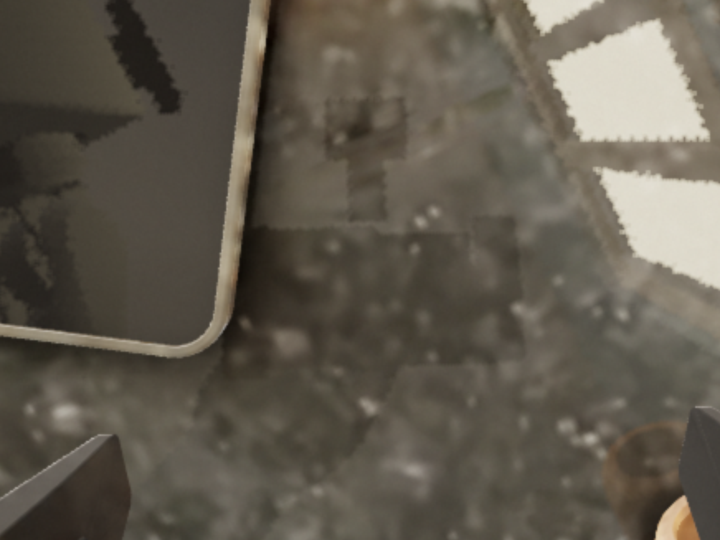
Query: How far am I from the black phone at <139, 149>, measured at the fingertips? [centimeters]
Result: approx. 9.2 centimeters
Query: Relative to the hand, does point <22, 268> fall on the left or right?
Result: left
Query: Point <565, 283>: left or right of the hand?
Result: right
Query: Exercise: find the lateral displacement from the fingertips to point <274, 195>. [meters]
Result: left: 0.029 meters
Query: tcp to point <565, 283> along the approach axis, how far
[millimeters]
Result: approx. 66 millimeters
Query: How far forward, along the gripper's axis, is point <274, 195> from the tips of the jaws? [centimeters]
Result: approx. 7.2 centimeters
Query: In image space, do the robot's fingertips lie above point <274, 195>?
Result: no
